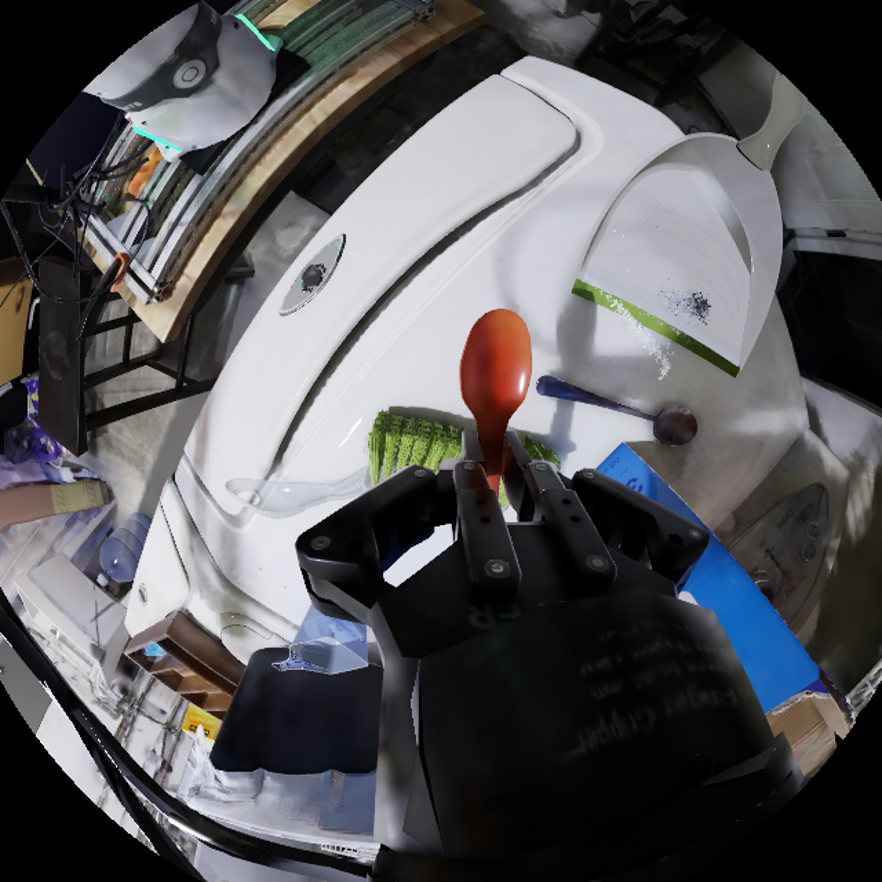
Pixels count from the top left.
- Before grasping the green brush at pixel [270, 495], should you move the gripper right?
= No.
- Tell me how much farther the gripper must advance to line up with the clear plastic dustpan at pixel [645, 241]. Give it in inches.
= 3.7
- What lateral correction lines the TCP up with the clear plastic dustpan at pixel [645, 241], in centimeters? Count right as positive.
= 13.9
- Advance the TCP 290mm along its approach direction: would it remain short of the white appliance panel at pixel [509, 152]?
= No.
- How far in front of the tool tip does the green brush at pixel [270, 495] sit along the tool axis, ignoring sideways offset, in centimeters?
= 9.1
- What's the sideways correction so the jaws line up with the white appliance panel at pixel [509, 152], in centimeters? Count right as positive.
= 3.2
